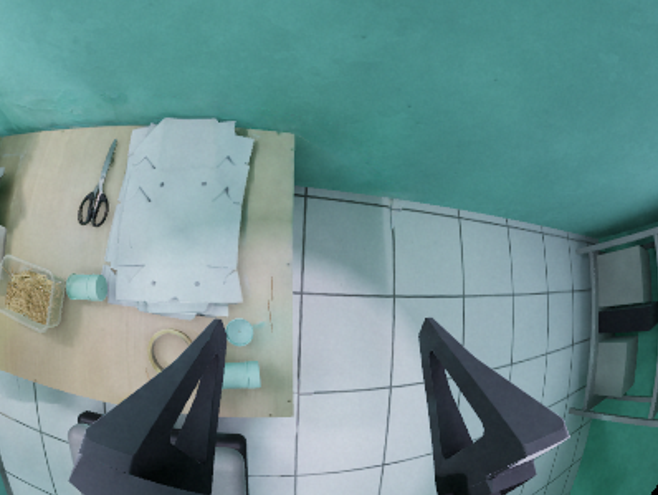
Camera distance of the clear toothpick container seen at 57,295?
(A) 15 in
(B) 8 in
A
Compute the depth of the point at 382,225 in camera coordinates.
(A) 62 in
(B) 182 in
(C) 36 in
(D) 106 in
C
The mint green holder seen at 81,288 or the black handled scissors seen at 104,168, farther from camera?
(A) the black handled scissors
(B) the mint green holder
A
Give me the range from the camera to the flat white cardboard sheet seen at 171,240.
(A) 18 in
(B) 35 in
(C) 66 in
A
